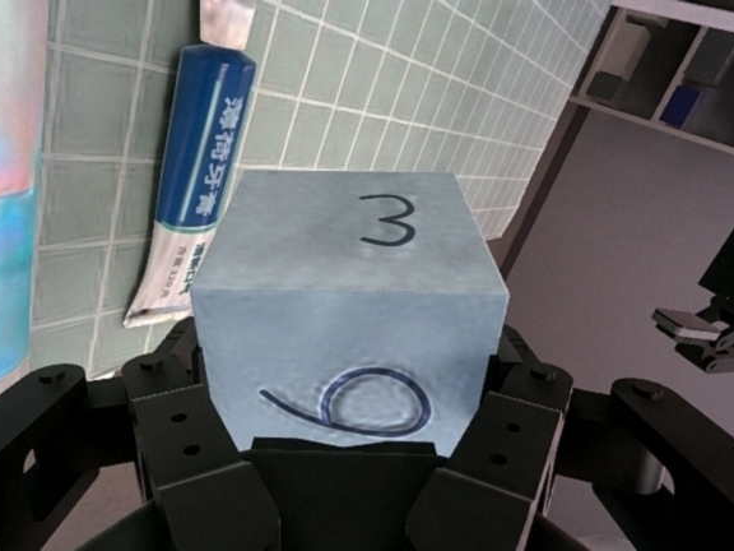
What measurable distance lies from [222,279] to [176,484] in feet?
0.179

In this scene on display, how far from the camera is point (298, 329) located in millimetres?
115

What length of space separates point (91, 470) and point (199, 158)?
18.5 centimetres

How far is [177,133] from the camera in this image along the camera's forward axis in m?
0.250

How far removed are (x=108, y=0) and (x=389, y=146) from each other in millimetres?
270

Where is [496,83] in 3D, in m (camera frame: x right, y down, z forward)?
(0.135, -0.203, 0.559)

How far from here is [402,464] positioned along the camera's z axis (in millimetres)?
82

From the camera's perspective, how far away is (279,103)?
32.1cm

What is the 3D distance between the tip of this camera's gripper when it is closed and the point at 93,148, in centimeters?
16.8

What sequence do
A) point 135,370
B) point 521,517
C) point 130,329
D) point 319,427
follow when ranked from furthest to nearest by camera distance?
point 130,329 → point 319,427 → point 135,370 → point 521,517

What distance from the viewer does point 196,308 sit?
11.1cm

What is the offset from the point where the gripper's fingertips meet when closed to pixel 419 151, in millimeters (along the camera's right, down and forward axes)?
(56, -136, 344)

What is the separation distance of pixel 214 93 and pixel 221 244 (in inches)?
5.79

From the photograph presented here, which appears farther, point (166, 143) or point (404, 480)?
point (166, 143)

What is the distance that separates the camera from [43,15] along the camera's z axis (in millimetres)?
164

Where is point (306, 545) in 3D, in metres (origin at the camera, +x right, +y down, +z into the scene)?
(-0.008, 0.035, 0.066)

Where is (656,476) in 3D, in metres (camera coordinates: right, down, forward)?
(0.056, 0.039, 0.105)

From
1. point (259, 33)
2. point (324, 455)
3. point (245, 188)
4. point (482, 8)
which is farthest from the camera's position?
point (482, 8)

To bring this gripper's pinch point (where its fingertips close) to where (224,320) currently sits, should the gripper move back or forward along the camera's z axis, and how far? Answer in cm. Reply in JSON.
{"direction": "back", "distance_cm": 4.0}

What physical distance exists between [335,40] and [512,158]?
443 mm

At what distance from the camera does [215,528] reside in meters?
0.057

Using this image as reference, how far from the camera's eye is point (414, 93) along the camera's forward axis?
0.440 metres

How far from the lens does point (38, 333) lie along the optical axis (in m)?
0.261

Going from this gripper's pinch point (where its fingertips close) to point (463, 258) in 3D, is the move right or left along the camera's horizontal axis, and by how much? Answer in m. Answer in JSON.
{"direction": "right", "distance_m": 0.029}

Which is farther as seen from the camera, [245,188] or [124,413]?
[245,188]

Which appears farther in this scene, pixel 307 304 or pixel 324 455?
pixel 307 304

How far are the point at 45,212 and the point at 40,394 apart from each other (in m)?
0.173
